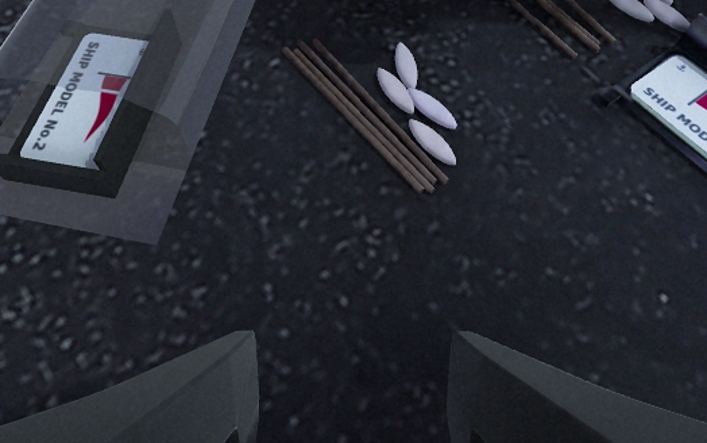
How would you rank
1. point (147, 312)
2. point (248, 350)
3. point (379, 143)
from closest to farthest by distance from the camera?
point (248, 350)
point (147, 312)
point (379, 143)

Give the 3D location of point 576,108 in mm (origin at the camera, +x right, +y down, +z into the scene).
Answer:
(73, -37, 184)

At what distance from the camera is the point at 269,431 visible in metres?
0.13

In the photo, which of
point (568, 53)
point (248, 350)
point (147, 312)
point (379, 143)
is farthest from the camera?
point (568, 53)

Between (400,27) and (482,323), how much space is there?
110 millimetres

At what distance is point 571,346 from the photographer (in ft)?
0.48

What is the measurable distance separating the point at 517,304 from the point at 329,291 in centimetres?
5.1

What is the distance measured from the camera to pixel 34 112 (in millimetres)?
170

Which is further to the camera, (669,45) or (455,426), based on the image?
(669,45)

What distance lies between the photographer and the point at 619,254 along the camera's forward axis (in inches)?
6.27

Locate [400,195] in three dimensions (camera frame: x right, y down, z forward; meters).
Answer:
(0.014, -0.008, 0.166)

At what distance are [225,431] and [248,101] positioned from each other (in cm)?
13.6

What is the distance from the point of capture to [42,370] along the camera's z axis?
140 mm

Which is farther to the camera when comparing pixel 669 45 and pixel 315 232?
pixel 669 45

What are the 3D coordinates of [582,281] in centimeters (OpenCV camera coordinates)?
(6.3, 1.7, 15.5)

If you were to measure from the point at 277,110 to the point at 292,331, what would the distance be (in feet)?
0.24

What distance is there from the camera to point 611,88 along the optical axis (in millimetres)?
184

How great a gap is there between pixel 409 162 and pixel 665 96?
8.8 centimetres

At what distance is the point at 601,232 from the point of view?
0.532 ft

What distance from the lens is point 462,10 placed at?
204 mm

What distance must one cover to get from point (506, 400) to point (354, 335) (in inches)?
3.68

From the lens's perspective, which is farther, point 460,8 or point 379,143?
point 460,8

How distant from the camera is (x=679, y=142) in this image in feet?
0.57
